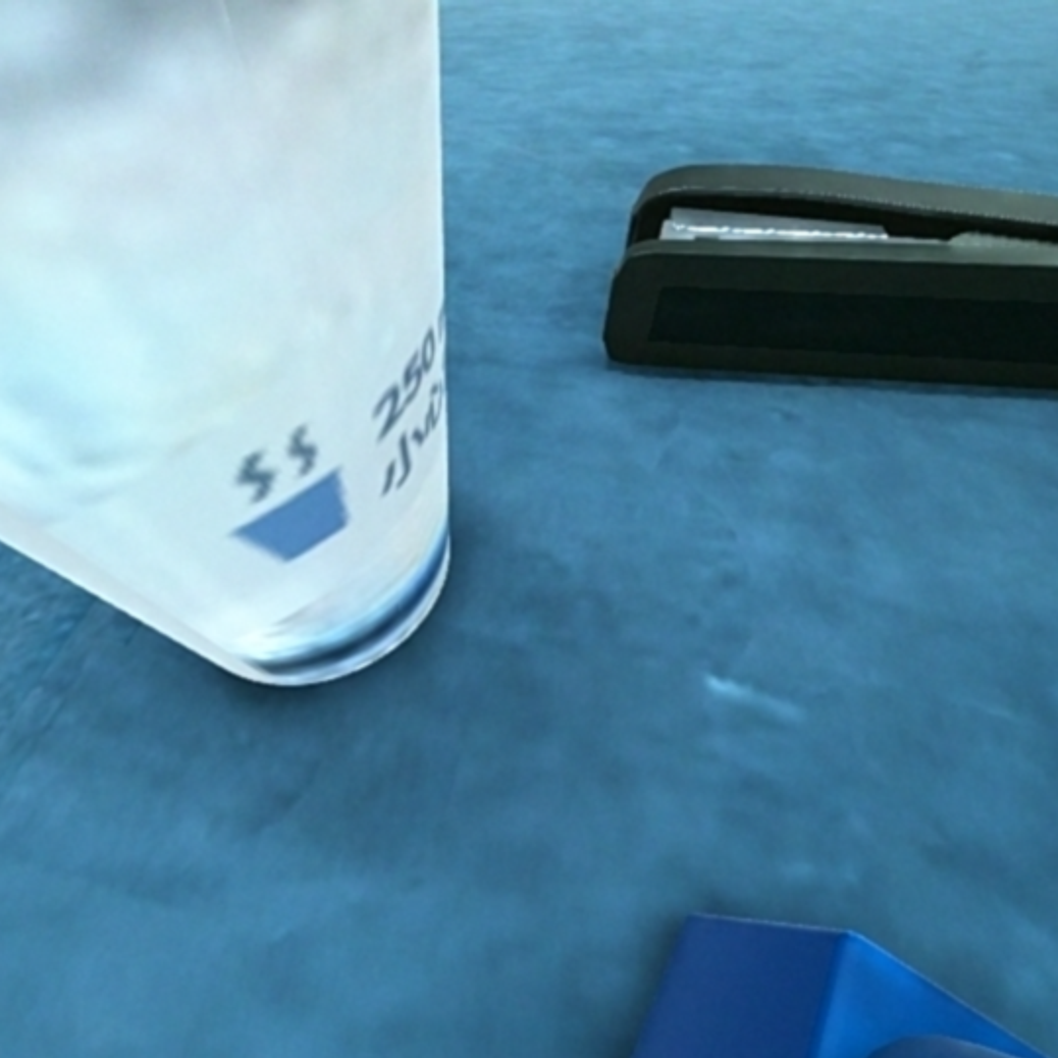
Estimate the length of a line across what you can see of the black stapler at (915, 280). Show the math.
True size ≈ 4.9 cm
Endpoints: (909, 382), (922, 180)
Apparent size = √((922 − 909)² + (382 − 180)²) = 202 px
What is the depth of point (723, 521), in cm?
10.3
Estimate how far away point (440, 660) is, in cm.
9.0
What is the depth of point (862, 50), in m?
0.264
